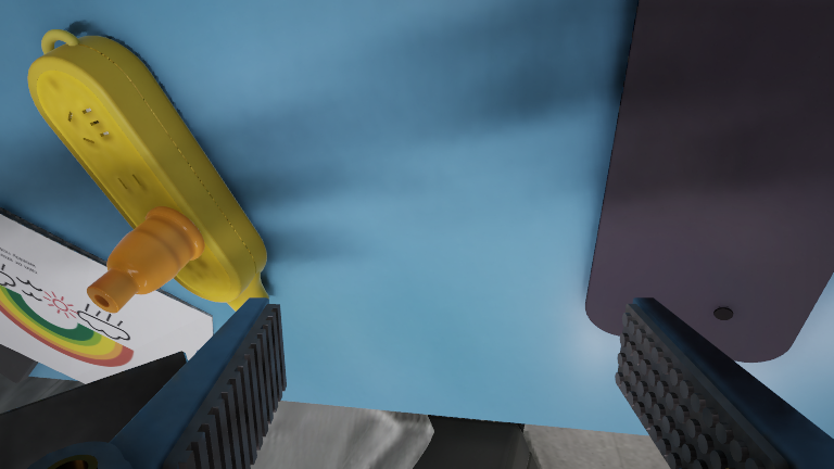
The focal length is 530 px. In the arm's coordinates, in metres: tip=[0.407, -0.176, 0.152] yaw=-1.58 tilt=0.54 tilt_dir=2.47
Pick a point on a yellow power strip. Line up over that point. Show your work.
Yellow power strip: at (95, 105)
Where the gripper would land: (528, 129)
Error right in the image ≈ -0.198 m
Error up in the image ≈ -0.011 m (as if seen from straight overhead; perspective puts the point's pixel above the landing spot)
Image right, in the arm's axes = (cos(yaw), sin(yaw)) = (cos(-1.58), sin(-1.58)) = (-0.009, -1.000)
Image up, in the arm's axes = (-sin(yaw), cos(yaw)) = (1.000, -0.009)
Move = error right × image right + error up × image up = -0.198 × (-0.009, -1.000) + (-0.011) × (1.000, -0.009) = (-0.009, 0.198) m
Target = tip + move = (0.407, -0.176) + (-0.009, 0.198) = (0.398, 0.022) m
Distance to move = √((-0.009)² + 0.198²) = 0.198 m
Lined up before the move (within 0.02 m)? 0.198 ≥ 0.02, so no
